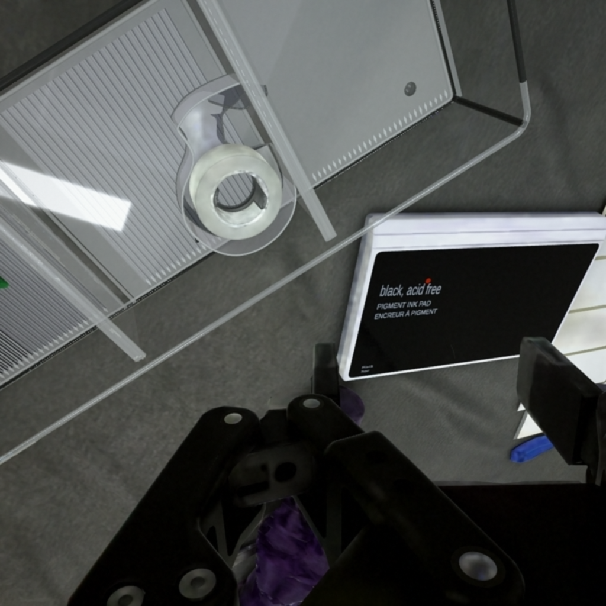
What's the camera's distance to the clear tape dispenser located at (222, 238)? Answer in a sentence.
Relative to the camera, the clear tape dispenser located at (222, 238) sits at a depth of 26.8 centimeters.
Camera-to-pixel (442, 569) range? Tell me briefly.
Along the camera's viewing axis, pixel (442, 569) is 6.6 centimeters out.
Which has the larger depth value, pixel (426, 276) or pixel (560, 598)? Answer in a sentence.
Of pixel (426, 276) and pixel (560, 598), the one sitting further away is pixel (426, 276).
